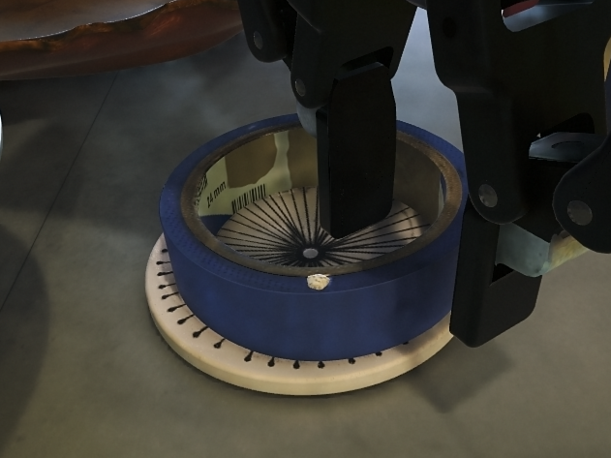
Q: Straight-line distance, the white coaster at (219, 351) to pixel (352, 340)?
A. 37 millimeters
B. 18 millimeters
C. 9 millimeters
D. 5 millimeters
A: A.
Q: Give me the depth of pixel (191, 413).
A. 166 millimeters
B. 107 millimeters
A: A.
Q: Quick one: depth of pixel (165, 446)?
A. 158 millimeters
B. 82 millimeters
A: A.
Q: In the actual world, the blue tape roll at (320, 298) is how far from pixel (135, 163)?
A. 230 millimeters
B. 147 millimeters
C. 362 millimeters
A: B.
